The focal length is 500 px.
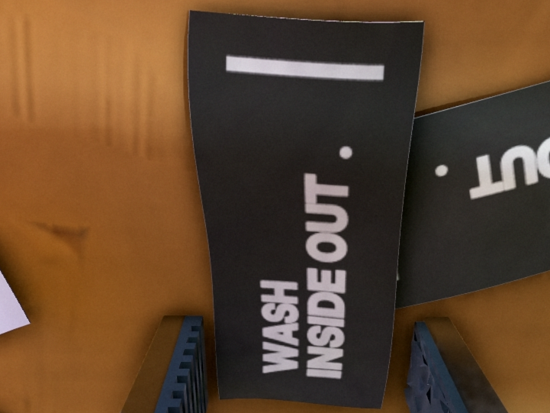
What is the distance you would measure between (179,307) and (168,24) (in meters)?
0.060

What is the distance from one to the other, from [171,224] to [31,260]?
0.105ft

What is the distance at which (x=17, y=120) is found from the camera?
0.317 ft

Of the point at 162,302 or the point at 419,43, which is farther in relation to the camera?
the point at 162,302

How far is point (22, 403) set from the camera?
0.401 feet

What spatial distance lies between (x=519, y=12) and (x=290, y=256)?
6.2cm

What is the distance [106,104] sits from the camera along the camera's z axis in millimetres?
95

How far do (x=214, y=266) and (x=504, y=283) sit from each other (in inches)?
2.48

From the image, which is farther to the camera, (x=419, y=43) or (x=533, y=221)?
(x=533, y=221)

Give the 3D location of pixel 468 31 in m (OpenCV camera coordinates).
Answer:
(0.035, -0.032, 0.089)

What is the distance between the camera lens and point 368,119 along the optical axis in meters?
0.087

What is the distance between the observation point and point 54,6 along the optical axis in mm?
89

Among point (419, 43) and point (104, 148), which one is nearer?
point (419, 43)

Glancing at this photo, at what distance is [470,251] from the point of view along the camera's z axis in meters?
0.103

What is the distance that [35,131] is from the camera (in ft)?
0.320

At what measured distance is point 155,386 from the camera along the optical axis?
3.56 inches

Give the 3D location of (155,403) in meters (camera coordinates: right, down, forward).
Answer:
(-0.021, 0.034, 0.087)
